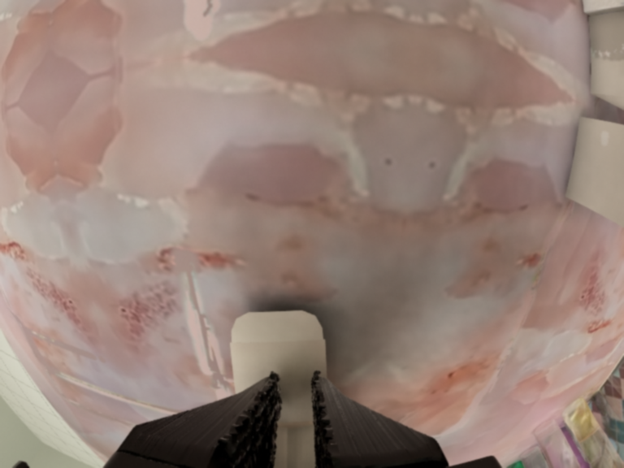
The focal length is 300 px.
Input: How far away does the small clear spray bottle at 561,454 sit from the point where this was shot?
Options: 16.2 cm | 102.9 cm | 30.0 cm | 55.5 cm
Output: 16.2 cm
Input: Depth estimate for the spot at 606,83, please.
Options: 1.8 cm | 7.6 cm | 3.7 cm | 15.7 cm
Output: 7.6 cm
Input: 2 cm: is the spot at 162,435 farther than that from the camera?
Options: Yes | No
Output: Yes
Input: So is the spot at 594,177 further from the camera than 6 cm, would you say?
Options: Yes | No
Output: Yes
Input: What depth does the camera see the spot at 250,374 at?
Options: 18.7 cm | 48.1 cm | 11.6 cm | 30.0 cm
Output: 11.6 cm
